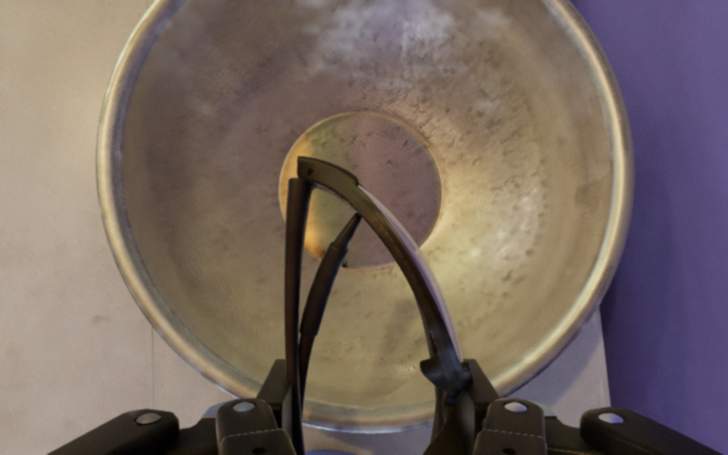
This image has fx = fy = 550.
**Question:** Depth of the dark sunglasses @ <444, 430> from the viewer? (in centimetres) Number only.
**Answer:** 14.8

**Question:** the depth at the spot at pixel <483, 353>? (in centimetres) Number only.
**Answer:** 21.9

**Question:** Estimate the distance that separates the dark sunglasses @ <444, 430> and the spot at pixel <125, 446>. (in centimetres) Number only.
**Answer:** 8.2

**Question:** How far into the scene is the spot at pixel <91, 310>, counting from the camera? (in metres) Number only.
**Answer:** 0.259

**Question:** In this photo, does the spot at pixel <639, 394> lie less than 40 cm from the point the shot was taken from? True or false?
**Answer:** true

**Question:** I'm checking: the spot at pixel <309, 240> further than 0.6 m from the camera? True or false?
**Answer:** false

